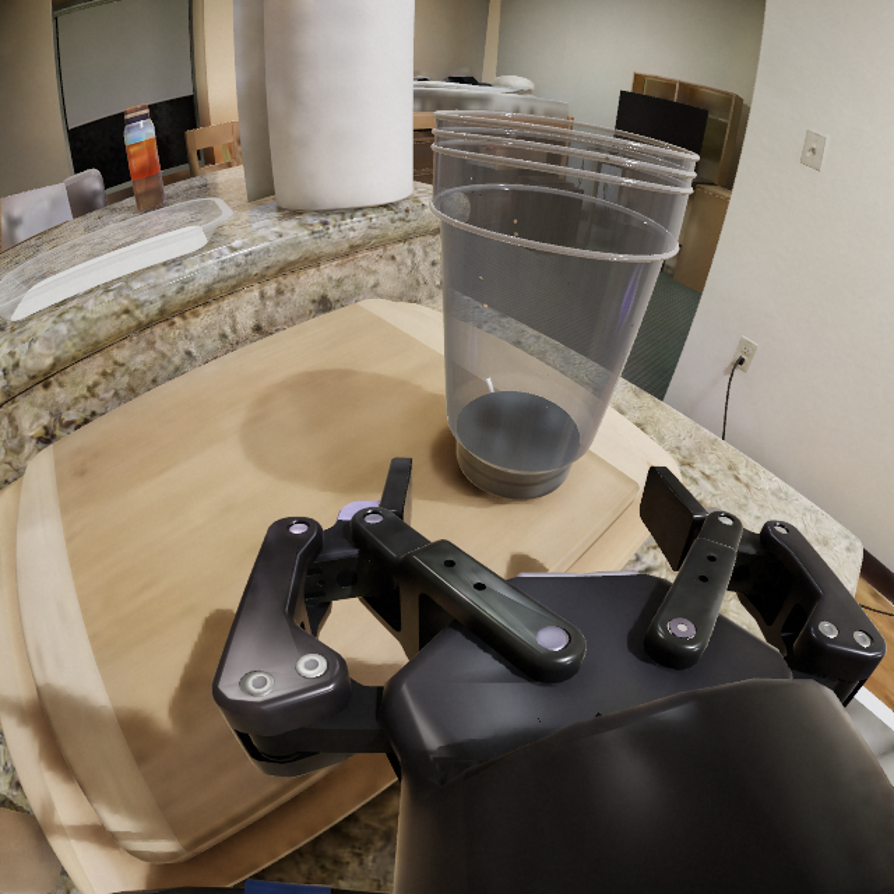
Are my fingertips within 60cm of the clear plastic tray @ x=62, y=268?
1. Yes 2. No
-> 1.
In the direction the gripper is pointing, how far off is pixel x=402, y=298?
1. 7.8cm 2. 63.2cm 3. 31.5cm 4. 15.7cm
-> 3.
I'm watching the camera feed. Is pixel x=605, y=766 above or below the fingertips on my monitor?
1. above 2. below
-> 2.
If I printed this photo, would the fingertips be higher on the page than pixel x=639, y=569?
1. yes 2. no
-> 1.
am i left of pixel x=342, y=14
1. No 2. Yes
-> 1.
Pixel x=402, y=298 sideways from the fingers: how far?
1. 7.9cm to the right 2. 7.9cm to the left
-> 2.
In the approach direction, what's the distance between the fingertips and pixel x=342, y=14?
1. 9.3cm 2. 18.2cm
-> 2.
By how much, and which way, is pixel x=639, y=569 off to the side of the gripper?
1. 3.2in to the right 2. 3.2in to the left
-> 1.
